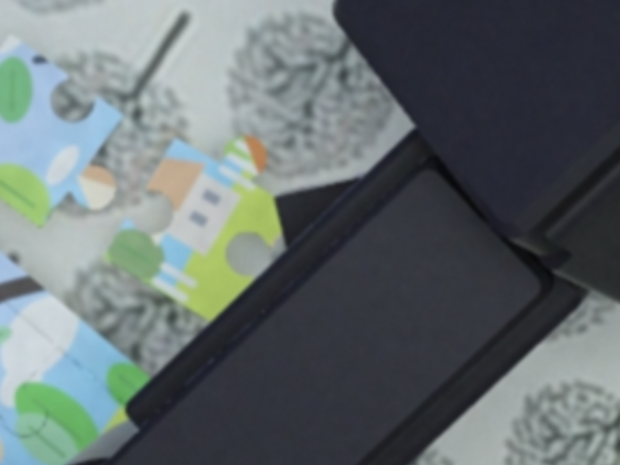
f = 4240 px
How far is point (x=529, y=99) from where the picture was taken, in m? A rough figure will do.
It's roughly 0.95 m from the lens.
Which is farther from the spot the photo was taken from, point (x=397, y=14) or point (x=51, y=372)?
The farther one is point (x=51, y=372).
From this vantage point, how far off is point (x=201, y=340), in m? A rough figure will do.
It's 1.00 m away.
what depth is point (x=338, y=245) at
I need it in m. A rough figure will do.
Approximately 0.99 m.
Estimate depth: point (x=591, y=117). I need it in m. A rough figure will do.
Estimated at 0.94 m.
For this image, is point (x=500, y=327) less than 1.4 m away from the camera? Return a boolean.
true
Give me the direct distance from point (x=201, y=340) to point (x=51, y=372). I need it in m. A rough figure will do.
roughly 0.26 m
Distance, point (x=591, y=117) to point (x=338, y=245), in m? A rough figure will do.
Just about 0.08 m.
